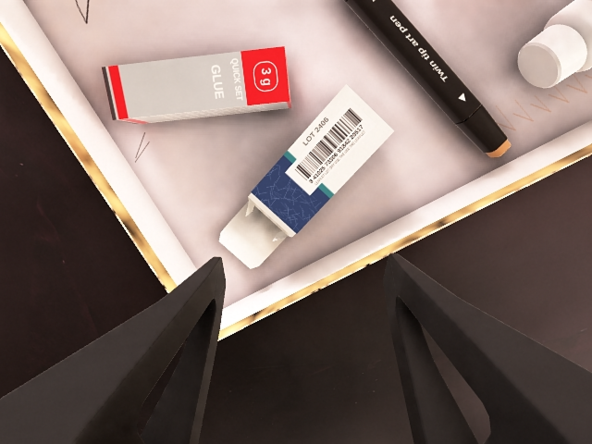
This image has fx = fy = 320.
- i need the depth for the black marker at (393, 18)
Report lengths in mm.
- 165 mm.
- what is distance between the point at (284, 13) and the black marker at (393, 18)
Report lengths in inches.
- 2.4 in.
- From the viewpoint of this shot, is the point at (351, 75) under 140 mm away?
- No.
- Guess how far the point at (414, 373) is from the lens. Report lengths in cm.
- 9.2 cm.
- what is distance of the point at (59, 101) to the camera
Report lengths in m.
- 0.170 m.
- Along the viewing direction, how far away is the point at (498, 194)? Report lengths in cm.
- 16.8 cm.
